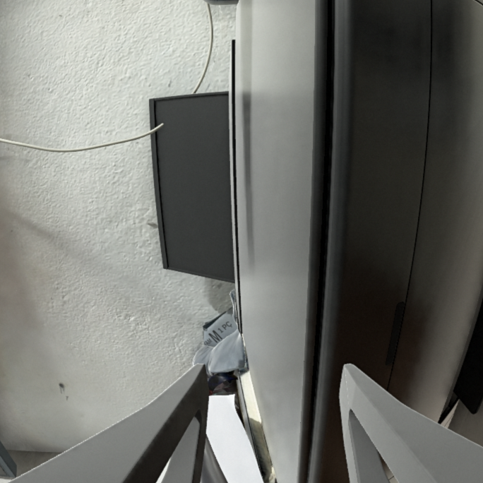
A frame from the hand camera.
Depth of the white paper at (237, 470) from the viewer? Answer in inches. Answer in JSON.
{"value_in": 15.4}
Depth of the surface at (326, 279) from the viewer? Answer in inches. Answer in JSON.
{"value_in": 4.9}
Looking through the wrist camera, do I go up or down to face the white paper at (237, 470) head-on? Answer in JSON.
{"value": "down"}
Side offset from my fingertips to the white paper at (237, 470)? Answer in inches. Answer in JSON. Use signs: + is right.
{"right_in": -1.9}
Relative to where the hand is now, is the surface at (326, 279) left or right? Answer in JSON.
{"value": "right"}
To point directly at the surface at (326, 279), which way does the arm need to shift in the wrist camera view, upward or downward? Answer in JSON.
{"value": "up"}
